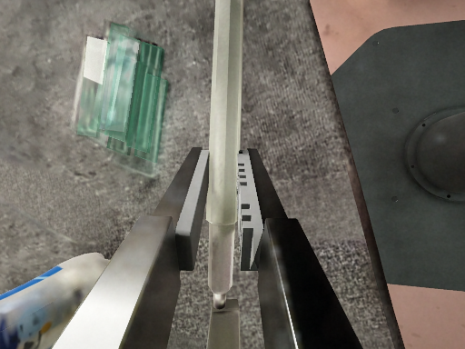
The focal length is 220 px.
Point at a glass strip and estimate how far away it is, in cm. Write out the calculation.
Location: (97, 81)
Edges: (88, 136), (99, 39)
Size in the image = √((99 − 88)² + (136 − 39)²) = 98 px
True size ≈ 10.0 cm
Distance from the camera = focal length × true size / size in the image = 220 × 10.0 / 98 = 22.4 cm
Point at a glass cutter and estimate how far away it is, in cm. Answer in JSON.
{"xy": [220, 144], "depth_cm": 7.4}
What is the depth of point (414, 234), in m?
0.470
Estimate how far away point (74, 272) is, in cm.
17.8
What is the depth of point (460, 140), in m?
0.352
